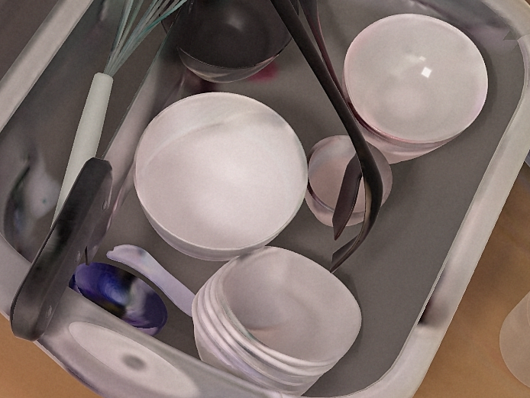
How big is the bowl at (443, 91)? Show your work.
Physical size ≈ 9.0 cm
Opposite edges: (344, 78), (487, 78)
Size in pixels = 487 - 344 = 143 px
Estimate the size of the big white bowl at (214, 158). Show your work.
Physical size ≈ 10.4 cm
Opposite edges: (158, 113), (278, 234)
Size in pixels = √((278 - 158)² + (234 - 113)²) = 170 px
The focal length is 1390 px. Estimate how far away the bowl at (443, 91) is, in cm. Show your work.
Distance from the camera = focal length · physical size / size in pixels = 1390 · 9.0 / 143 = 87.5 cm
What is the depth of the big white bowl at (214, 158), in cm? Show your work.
Distance from the camera = focal length · physical size / size in pixels = 1390 · 10.4 / 170 = 85.0 cm
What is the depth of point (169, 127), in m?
0.869
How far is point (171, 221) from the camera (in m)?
0.880
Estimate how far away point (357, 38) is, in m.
0.873
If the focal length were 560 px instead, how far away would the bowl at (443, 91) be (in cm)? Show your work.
Distance from the camera = focal length · physical size / size in pixels = 560 · 9.0 / 143 = 35.2 cm
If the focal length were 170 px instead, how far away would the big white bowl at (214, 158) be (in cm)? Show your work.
Distance from the camera = focal length · physical size / size in pixels = 170 · 10.4 / 170 = 10.4 cm
